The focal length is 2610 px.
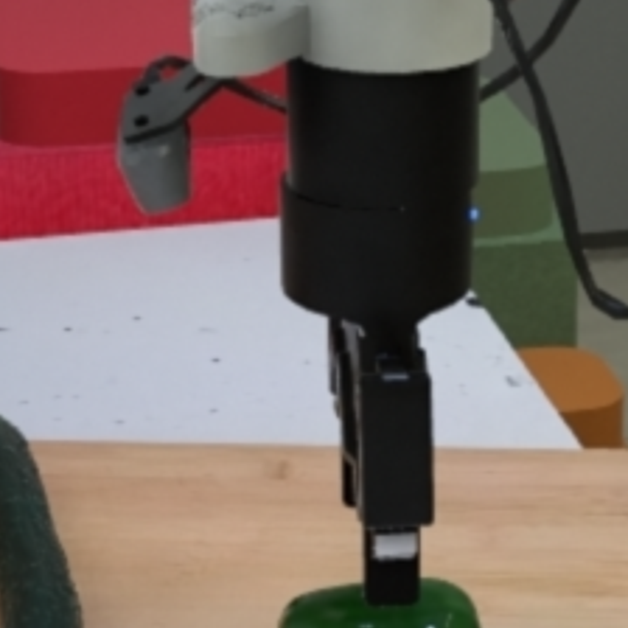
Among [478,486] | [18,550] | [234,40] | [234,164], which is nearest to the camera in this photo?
[234,40]

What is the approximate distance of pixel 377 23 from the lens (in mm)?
937

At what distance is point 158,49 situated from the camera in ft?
6.13

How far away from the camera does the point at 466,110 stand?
970mm

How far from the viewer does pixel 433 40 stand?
3.088 feet

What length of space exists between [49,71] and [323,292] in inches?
34.26

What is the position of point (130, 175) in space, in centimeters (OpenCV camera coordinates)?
(-6.6, -5.0, 93.7)

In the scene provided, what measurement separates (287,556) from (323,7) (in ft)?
1.22

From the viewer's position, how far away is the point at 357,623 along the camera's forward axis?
1049 millimetres

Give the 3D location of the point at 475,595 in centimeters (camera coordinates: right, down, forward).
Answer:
(7.4, 12.9, 119.6)

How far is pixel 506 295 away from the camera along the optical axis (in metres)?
2.08

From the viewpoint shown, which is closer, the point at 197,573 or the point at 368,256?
the point at 368,256

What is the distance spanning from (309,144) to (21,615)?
0.895 feet

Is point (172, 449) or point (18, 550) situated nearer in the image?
point (18, 550)

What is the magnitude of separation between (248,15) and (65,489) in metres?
0.44

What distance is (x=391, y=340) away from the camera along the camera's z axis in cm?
98.5

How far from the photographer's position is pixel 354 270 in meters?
0.98

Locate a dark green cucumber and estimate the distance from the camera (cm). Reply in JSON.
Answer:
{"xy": [26, 525], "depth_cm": 119.3}
